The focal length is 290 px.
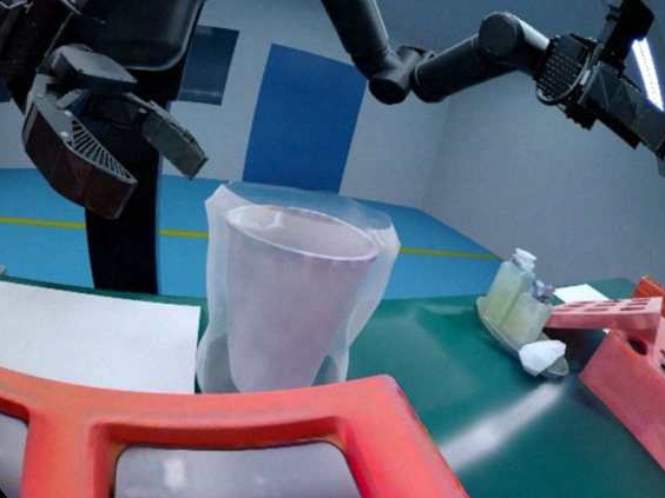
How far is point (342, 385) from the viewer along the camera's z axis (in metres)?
0.103

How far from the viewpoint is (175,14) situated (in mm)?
223

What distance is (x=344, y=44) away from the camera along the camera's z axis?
417mm

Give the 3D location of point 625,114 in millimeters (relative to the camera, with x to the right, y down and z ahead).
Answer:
(182, -83, 96)

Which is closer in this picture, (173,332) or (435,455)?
(435,455)

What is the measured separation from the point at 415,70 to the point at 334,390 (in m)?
0.510

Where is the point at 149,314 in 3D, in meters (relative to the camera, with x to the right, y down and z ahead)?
(-0.193, 0.070, 0.255)

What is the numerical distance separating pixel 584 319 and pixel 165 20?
2.296 ft

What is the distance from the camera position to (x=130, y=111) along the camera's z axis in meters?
0.180

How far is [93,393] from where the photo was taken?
0.210 ft

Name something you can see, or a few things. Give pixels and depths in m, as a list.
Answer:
- small pink rack [585,317]: 0.310 m

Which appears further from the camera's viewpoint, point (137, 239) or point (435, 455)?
point (137, 239)

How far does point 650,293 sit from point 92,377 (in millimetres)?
1757

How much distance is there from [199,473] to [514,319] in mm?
452

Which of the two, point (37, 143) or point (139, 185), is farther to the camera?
point (139, 185)

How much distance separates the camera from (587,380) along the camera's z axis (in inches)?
10.84

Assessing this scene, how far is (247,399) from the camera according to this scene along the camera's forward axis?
0.087 metres

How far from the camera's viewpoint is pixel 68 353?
0.169m
